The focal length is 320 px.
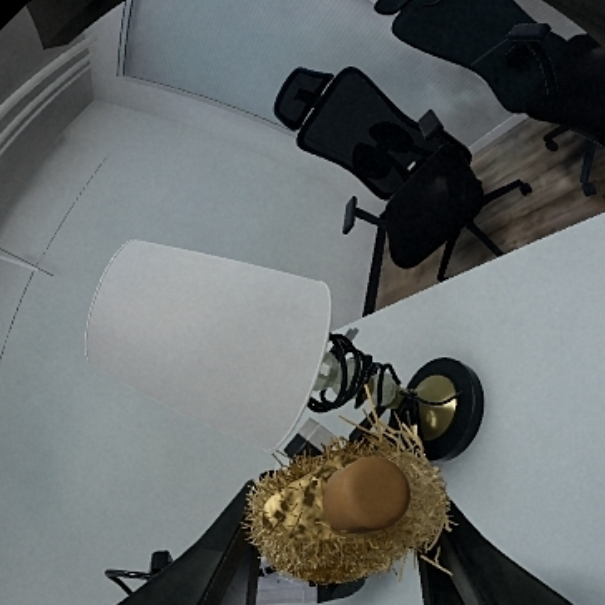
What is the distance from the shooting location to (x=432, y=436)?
320mm

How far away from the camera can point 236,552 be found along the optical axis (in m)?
0.058

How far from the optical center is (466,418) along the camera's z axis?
293 millimetres

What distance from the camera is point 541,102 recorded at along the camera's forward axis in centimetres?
77.2

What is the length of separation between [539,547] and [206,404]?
0.309 m

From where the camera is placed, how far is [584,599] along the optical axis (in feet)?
0.309

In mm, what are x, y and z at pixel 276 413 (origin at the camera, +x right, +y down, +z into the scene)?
(-19, 77, 216)

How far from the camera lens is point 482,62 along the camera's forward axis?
0.839 m

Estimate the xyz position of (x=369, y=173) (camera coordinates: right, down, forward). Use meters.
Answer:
(0.322, -0.660, 1.517)

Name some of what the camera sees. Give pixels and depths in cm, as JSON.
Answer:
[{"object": "office chair", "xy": [559, 92], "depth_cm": 69.3}, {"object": "table lamp", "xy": [177, 351], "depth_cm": 20.4}]

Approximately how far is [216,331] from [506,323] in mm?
307

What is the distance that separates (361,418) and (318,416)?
0.578ft

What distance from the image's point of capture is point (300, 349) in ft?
0.714

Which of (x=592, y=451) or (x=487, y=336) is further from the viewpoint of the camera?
(x=487, y=336)

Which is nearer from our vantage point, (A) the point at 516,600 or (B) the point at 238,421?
(A) the point at 516,600

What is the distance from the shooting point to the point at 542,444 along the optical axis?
0.213 meters

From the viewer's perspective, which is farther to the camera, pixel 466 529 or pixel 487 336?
pixel 487 336

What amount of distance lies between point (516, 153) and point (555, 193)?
18.45 inches
